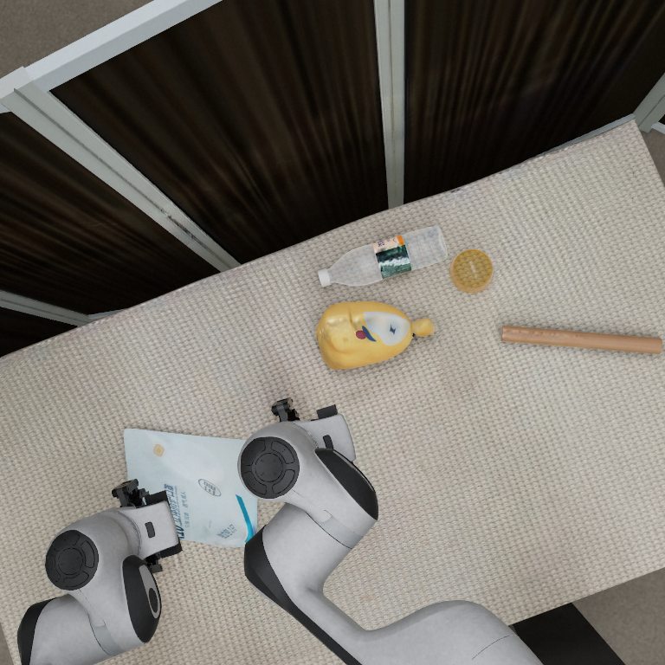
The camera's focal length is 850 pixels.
depth of the clear plastic bottle at column 392, row 251	1.43 m.
distance from camera to the surface at column 35, row 185	1.12 m.
measured depth of the brown stick at column 629, row 342	1.42 m.
the yellow plush toy at column 366, row 329 camera depth	1.39 m.
